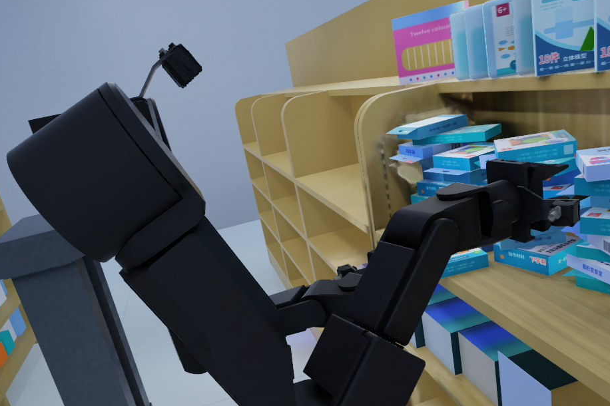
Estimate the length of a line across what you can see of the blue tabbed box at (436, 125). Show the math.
Physical span ~ 15.4 cm
Opposite edges: (397, 136), (466, 117)
Span in pixels = sqrt((466 - 397)**2 + (136 - 117)**2) = 72 px
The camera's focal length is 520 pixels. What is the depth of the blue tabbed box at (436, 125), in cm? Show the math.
Distance from the camera = focal length * physical span / span in pixels = 520 * 15.4 / 72 = 111.2 cm
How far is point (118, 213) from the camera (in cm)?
41.6
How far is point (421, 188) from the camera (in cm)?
120.3
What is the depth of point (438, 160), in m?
1.085
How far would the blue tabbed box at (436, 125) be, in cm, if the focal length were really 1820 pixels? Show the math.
Distance from the camera = focal length * physical span / span in pixels = 1820 * 15.4 / 72 = 389.3 cm
